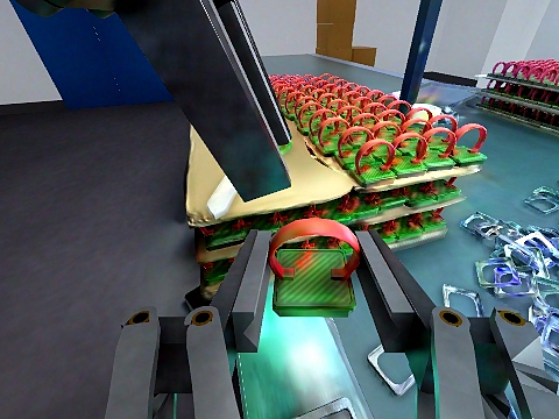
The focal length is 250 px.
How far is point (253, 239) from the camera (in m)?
0.13
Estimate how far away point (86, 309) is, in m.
1.13
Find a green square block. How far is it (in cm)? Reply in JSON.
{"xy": [320, 296], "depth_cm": 13.5}
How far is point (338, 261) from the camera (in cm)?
15.5
